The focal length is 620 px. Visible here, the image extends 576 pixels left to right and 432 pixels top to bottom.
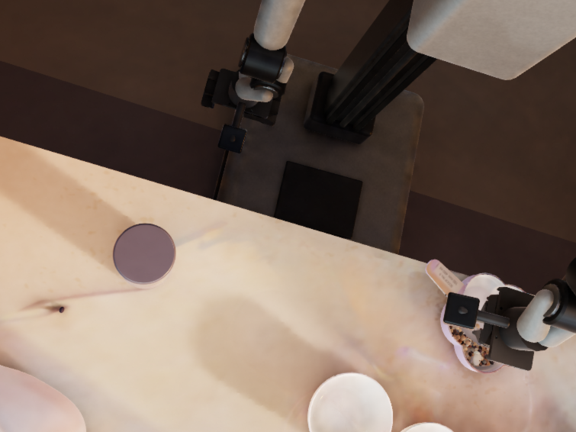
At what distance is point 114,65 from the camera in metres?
1.66

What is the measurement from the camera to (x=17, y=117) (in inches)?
62.63

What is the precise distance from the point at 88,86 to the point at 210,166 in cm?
38.1

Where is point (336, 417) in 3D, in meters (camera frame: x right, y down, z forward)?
(0.070, 0.286, 0.893)

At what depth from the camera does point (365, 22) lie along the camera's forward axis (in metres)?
1.84

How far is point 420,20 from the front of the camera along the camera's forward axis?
2.519 feet

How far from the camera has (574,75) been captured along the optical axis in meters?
1.96

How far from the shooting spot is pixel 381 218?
60.65 inches

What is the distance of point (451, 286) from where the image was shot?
92.1 centimetres

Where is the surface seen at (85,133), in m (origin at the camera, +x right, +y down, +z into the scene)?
(-0.523, -0.214, 1.620)

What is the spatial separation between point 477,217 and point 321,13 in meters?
0.76

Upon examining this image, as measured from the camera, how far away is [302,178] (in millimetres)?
1507

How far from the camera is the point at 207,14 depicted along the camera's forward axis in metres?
1.74

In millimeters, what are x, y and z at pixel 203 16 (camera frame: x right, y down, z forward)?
(-238, -563, 1736)
